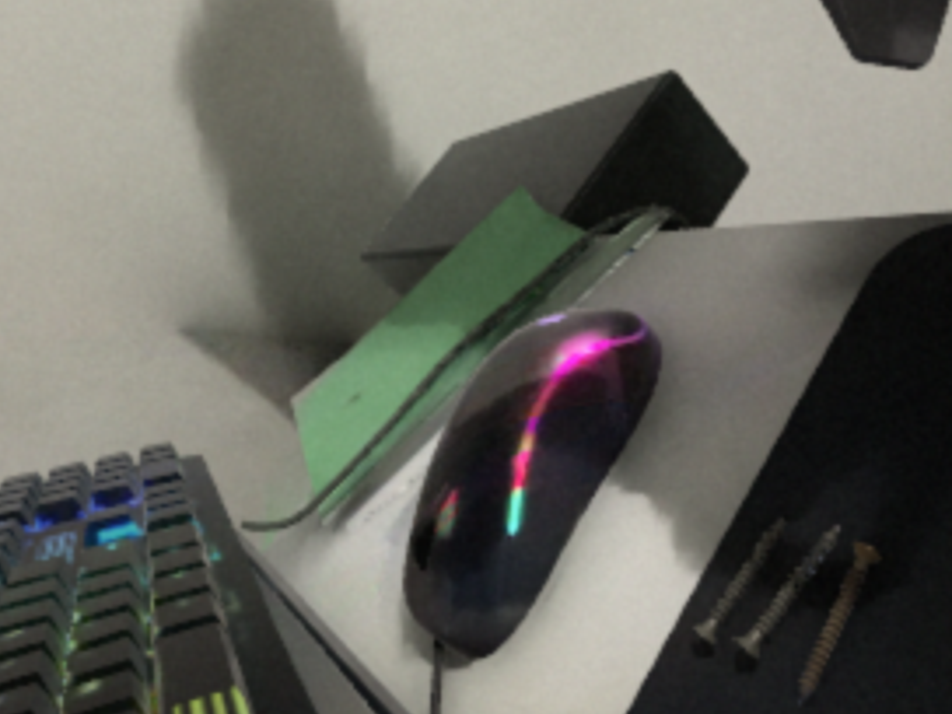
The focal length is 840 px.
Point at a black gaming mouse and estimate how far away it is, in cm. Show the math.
Position in the image: (519, 470)
Endpoints: (423, 626), (608, 308)
Size in pixels = √((608 - 423)² + (626 - 308)²) = 368 px
True size ≈ 12.6 cm
Distance from the camera = focal length · true size / size in pixels = 840 · 12.6 / 368 = 28.8 cm
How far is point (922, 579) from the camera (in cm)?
18.5
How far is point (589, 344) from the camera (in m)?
0.29
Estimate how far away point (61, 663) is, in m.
0.22
